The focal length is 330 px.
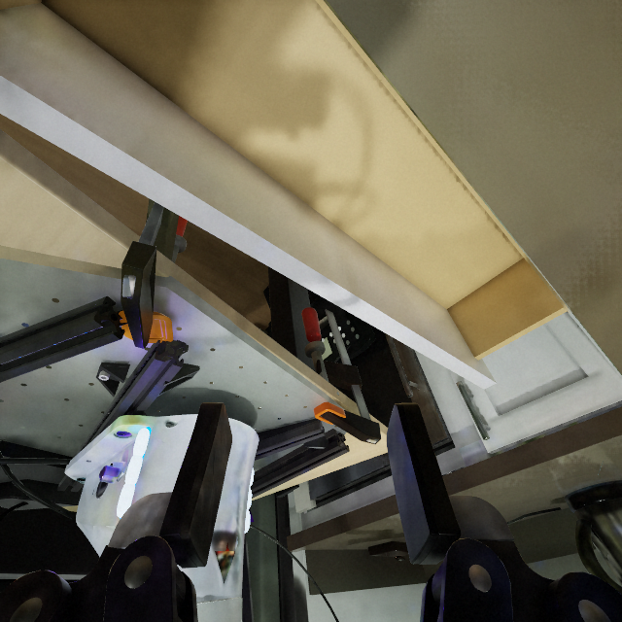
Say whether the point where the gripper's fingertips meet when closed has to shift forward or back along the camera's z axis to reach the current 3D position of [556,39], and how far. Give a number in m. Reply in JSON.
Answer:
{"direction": "forward", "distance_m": 0.023}

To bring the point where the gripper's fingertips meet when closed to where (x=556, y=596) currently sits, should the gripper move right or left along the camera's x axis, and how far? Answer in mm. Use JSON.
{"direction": "right", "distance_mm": 46}

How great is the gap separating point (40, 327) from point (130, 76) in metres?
0.203

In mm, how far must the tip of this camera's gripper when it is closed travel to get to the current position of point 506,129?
161

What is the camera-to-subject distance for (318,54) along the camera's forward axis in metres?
0.263

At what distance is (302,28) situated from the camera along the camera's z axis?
0.251 meters

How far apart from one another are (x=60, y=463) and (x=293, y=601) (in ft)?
2.959

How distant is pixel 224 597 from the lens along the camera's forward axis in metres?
0.261

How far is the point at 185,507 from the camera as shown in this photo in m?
0.076

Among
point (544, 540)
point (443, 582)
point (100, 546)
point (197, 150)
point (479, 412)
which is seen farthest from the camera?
point (544, 540)

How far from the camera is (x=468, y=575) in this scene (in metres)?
0.065

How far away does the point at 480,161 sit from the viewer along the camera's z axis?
0.169m

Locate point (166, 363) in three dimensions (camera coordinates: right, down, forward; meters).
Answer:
(-0.126, 0.046, 0.289)

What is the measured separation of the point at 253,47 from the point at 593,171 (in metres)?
0.248

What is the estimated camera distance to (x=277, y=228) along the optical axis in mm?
265

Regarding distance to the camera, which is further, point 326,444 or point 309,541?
point 309,541

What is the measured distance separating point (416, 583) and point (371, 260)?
1328 mm

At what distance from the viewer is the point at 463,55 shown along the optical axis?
0.135m

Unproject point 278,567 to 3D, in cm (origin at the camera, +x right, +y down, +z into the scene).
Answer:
(-9.6, 75.5, 97.2)

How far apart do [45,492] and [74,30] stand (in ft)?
1.679

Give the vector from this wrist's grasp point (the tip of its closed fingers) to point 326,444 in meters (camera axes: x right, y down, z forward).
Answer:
(0.022, 0.157, 0.359)

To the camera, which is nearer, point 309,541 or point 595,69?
point 595,69

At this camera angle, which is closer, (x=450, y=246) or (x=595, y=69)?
(x=595, y=69)

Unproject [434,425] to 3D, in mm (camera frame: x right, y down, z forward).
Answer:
(302, 279, 804)

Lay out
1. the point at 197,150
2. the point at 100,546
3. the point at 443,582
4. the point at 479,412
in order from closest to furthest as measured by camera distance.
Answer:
the point at 443,582 → the point at 197,150 → the point at 100,546 → the point at 479,412

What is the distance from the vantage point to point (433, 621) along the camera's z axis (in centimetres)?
7.5

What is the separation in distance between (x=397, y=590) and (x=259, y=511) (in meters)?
0.563
